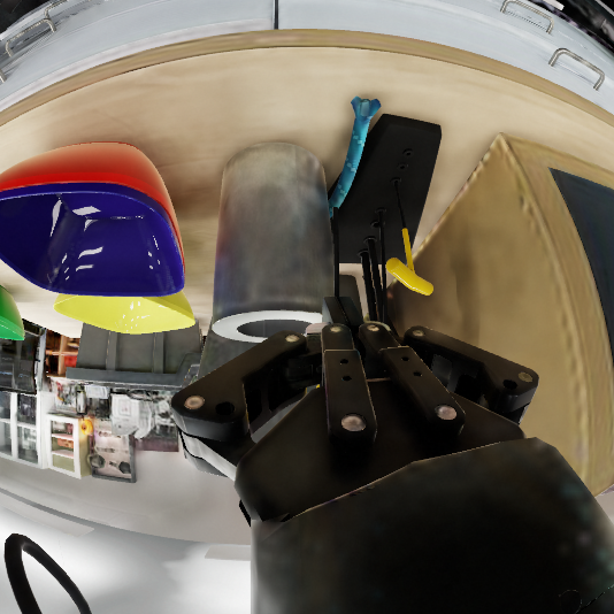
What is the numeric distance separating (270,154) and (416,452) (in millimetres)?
241

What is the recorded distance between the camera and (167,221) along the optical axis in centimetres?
19.4

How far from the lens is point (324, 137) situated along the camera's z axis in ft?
0.793

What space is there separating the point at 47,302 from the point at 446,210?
2.682ft

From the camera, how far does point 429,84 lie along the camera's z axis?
0.183 meters

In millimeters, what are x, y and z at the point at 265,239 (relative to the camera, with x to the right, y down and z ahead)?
(-29, -47, 212)

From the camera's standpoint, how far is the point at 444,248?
361 mm

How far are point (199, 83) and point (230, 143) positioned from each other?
0.068 meters

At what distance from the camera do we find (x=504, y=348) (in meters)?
0.249

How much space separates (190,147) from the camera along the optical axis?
0.778ft

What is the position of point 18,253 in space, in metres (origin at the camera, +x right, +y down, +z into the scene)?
(-0.296, -0.055, 0.220)

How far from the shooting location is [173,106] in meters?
0.191

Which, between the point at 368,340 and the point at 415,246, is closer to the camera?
the point at 368,340

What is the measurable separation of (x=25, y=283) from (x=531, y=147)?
0.819 m

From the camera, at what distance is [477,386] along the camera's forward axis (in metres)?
0.110

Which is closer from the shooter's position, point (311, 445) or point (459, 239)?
point (311, 445)

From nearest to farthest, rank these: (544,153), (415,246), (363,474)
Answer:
(363,474) → (544,153) → (415,246)
